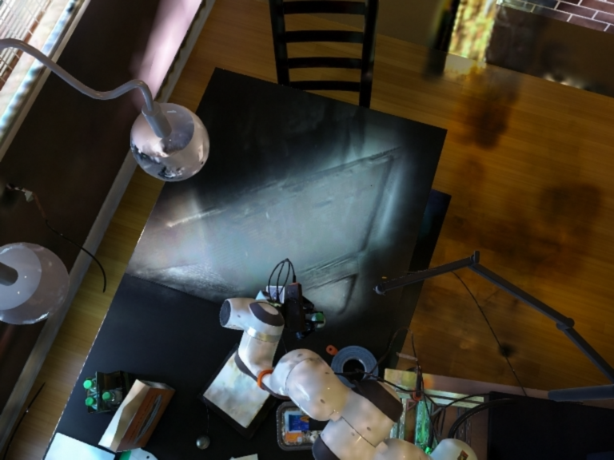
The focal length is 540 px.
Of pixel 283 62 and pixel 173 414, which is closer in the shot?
pixel 173 414

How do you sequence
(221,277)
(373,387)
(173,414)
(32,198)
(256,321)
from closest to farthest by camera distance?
(373,387) < (256,321) < (173,414) < (221,277) < (32,198)

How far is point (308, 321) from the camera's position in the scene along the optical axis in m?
1.60

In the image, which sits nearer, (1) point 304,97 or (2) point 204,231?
(2) point 204,231

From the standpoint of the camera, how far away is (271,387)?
1260mm

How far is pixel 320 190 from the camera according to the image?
2.00m

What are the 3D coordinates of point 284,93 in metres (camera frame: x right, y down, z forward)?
(-0.090, -0.544, 2.136)

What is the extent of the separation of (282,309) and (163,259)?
0.62 meters

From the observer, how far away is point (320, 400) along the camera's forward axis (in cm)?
109.6

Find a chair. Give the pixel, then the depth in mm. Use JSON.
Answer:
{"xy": [314, 5], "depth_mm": 1982}

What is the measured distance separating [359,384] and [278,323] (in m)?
0.32

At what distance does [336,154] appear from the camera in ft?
6.71

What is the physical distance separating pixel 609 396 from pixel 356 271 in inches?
33.19

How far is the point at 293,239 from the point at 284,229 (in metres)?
0.05

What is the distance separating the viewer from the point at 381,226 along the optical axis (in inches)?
76.68

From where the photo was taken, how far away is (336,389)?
111.2cm

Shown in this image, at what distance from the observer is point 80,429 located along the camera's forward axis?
5.744 ft

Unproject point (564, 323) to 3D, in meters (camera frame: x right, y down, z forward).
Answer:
(0.626, 0.227, 1.311)
